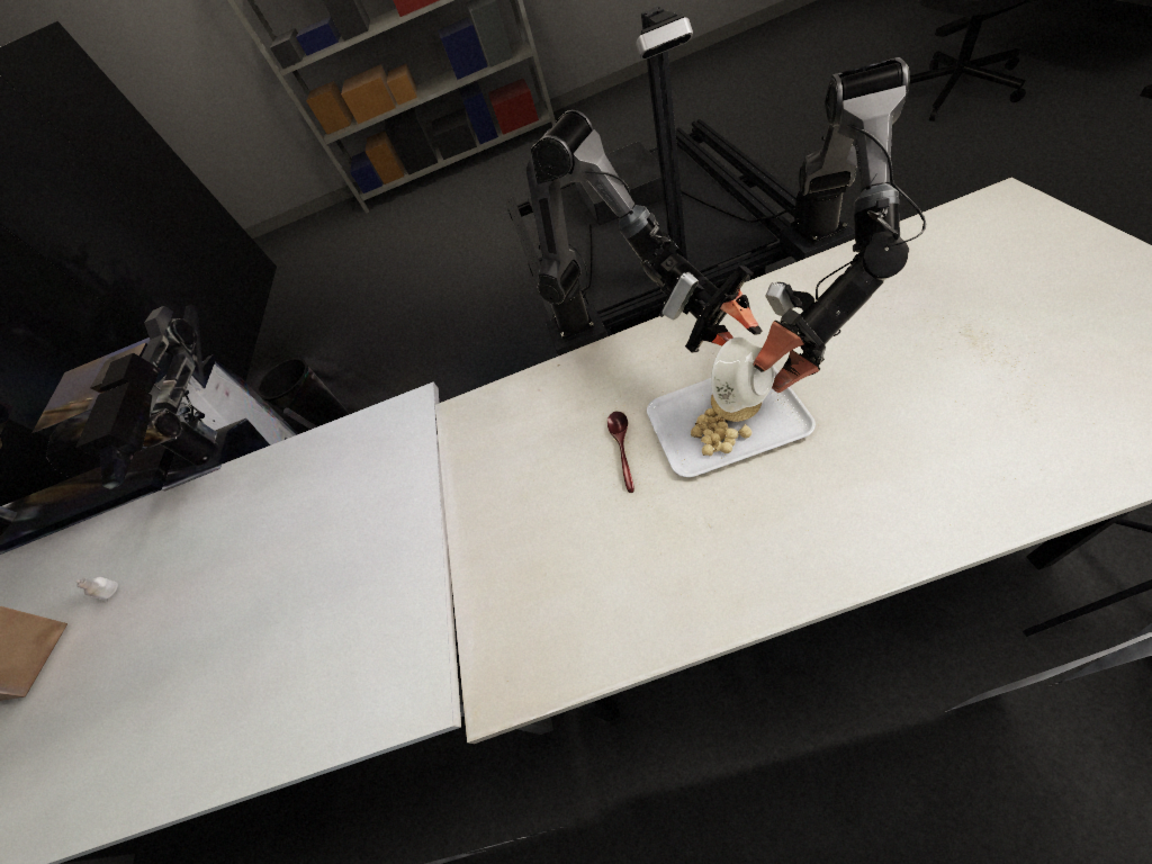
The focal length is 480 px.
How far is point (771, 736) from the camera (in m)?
1.20
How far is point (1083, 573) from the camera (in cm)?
122.2
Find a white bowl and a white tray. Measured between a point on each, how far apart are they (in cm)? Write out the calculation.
White bowl: at (736, 377), depth ≈ 75.0 cm
White tray: at (674, 414), depth ≈ 92.0 cm
Gap in the image plane ≈ 8.2 cm
Depth gap = 92.0 − 75.0 = 17.0 cm
Total distance = √(gap in the image plane² + depth gap²) = √(8.2² + 17.0²) = 18.9 cm
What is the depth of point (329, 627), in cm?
84.6
